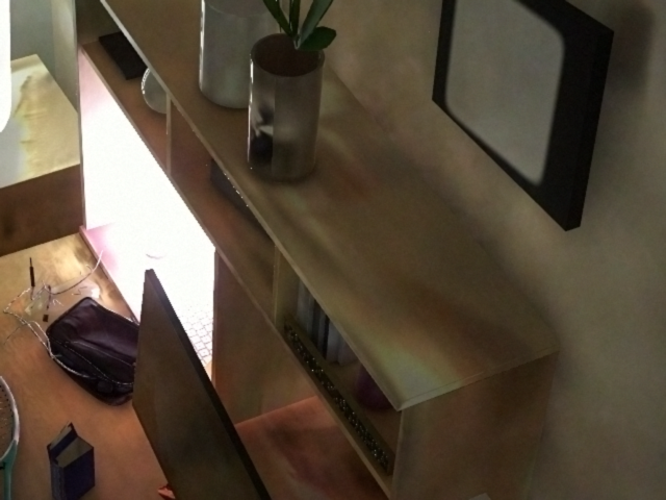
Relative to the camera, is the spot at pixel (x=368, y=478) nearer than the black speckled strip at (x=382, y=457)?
no
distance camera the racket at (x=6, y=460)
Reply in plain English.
The racket at (x=6, y=460) sits 315 cm from the camera.
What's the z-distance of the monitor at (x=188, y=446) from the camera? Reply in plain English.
The distance between the camera and the monitor at (x=188, y=446) comes out to 284 cm.
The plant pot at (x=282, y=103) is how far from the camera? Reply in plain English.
The depth of the plant pot at (x=282, y=103) is 258 cm.
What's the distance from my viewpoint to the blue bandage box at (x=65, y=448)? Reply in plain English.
The blue bandage box at (x=65, y=448) sits 310 cm from the camera.
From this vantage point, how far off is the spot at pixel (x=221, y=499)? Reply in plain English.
The photo places the spot at pixel (x=221, y=499) at a depth of 274 cm.
